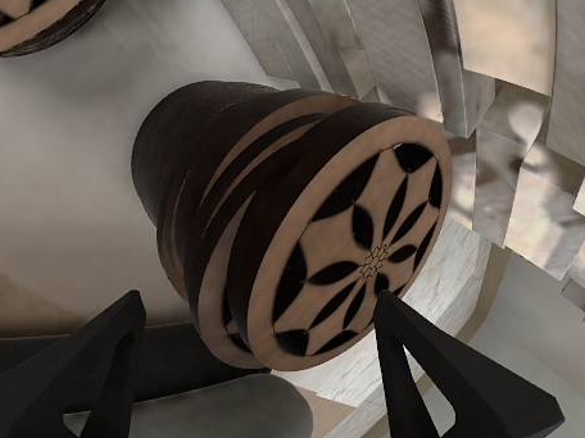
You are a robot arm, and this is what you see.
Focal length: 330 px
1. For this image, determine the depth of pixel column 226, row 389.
about 9.1 inches
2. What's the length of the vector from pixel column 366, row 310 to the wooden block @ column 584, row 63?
about 6.0 inches
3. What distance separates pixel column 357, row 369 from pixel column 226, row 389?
about 27.3 inches
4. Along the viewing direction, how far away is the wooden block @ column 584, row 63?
about 2.7 inches
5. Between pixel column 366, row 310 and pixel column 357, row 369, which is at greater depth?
pixel column 357, row 369
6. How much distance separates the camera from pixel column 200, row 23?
about 8.4 inches
